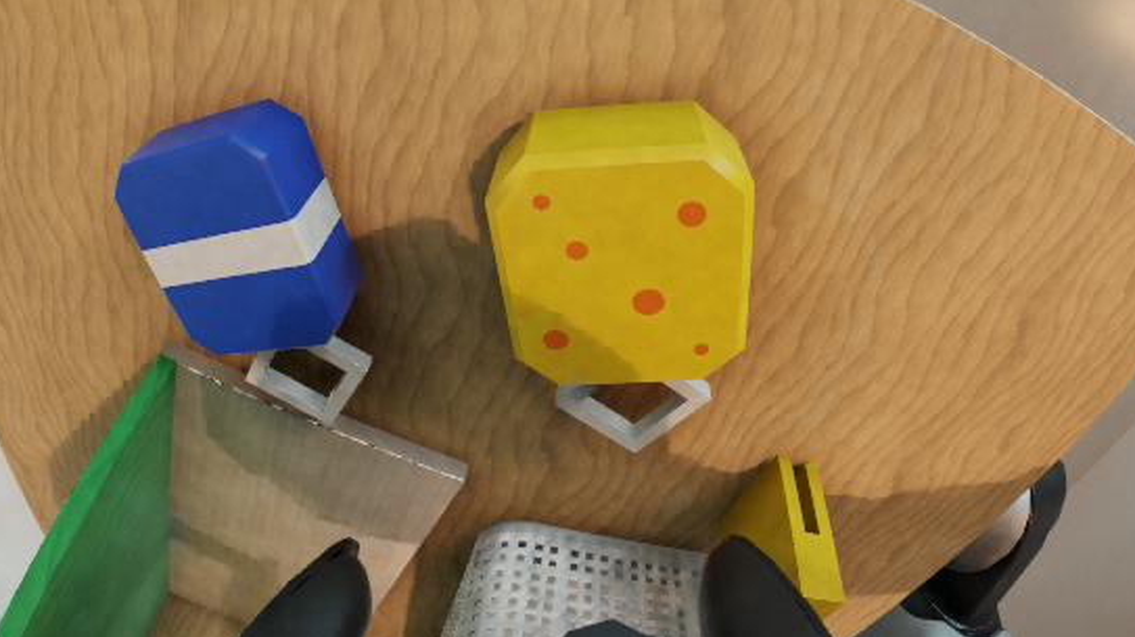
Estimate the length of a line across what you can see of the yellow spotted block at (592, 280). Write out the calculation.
True size ≈ 4.5 cm
Endpoints: (501, 286), (749, 270)
Apparent size = √((749 - 501)² + (286 - 270)²) = 249 px
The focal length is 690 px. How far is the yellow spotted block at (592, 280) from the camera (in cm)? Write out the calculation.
Distance from the camera = focal length × true size / apparent size = 690 × 4.5 / 249 = 12.5 cm
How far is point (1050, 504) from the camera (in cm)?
31.0
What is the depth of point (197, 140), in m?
0.118
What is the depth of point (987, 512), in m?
0.193
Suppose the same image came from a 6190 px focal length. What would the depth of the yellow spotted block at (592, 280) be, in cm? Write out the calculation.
Distance from the camera = focal length × true size / apparent size = 6190 × 4.5 / 249 = 111.9 cm
